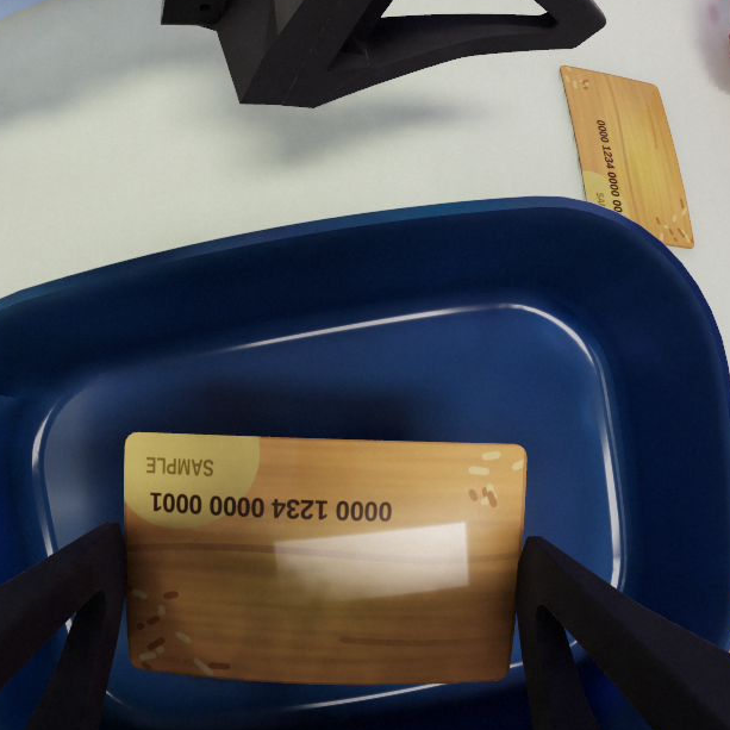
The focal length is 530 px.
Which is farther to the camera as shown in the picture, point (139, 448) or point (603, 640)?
point (139, 448)

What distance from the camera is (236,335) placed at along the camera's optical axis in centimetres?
18.4

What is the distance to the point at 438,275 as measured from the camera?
0.570 ft

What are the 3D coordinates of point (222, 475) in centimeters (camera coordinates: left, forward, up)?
(3.0, 10.6, -2.3)

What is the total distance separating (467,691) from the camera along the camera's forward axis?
17.3 cm

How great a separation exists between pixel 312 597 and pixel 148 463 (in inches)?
1.77

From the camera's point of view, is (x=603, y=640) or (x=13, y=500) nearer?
(x=603, y=640)

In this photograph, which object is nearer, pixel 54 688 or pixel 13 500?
pixel 54 688

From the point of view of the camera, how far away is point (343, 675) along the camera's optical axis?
102mm

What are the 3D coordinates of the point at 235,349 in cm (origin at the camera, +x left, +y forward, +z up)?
(4.6, 18.6, 0.6)

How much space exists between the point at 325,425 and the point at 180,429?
0.171 ft

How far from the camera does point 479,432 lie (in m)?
0.188

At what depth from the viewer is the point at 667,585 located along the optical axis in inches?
6.34

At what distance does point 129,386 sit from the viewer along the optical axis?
0.598ft

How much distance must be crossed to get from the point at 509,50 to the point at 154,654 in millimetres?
167

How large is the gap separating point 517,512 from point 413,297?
3.81 inches

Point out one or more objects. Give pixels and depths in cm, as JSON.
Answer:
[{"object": "wood-patterned credit card", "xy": [322, 540], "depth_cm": 10.6}]

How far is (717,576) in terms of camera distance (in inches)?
5.38
